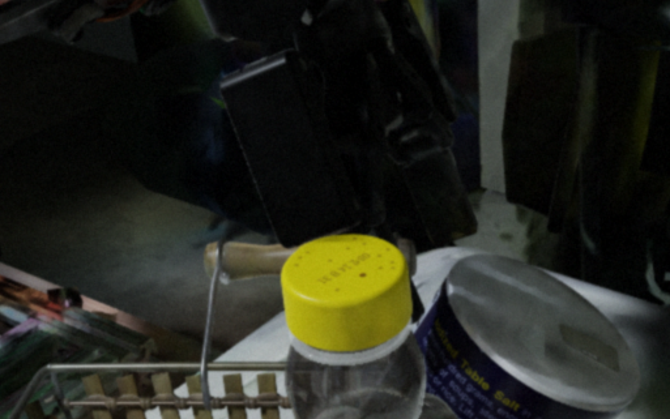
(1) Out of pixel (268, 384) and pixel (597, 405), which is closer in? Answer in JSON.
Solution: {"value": "pixel (597, 405)"}
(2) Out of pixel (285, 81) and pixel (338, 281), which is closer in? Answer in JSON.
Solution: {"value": "pixel (338, 281)"}
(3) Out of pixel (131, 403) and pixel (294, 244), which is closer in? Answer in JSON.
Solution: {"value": "pixel (294, 244)"}
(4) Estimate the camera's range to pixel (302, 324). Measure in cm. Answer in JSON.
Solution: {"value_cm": 28.7}
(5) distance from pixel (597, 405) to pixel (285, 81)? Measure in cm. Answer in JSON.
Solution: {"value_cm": 15.8}
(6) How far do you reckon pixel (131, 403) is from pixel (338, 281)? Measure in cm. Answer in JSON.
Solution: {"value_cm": 27.0}
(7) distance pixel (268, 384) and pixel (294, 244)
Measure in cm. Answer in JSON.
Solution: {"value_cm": 18.2}
